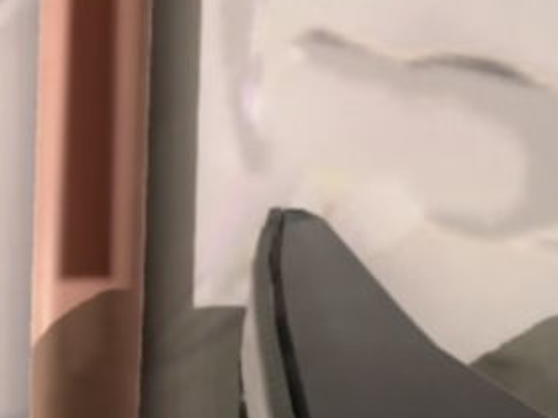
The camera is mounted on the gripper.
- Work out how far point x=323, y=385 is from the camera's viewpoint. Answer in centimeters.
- About 6.6 cm.
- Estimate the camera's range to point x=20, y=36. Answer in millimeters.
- About 136 mm.
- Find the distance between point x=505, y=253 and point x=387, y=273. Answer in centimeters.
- About 1.1 cm.
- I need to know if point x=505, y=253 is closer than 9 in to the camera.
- Yes.
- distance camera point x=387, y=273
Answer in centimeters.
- About 12.8 cm.
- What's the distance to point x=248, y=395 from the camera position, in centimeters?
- About 8.7 cm.
